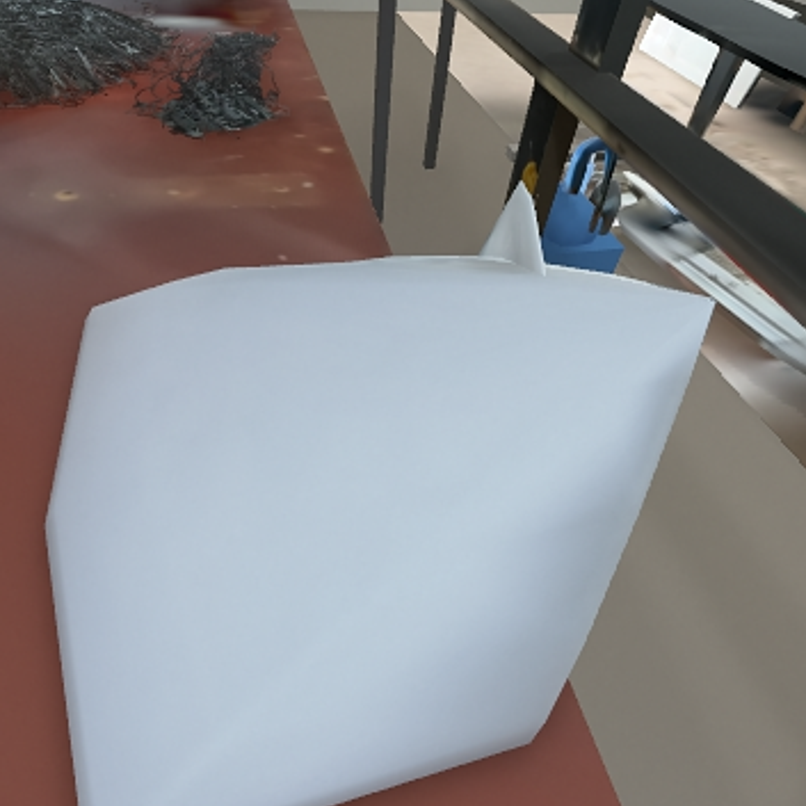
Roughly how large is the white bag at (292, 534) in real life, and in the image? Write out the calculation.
Real size: about 23.2 cm
Edges: (55, 603), (670, 426)
Size in pixels = sqrt((670 - 55)^2 + (603 - 426)^2) = 640 px
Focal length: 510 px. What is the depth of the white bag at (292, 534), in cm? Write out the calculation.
Distance = focal length * real size / size in pixels = 510 * 23.2 / 640 = 18.5 cm
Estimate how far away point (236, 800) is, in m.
0.149
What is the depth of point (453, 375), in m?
0.201
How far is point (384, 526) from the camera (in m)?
0.169
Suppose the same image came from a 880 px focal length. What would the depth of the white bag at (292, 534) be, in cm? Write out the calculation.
Distance = focal length * real size / size in pixels = 880 * 23.2 / 640 = 31.9 cm
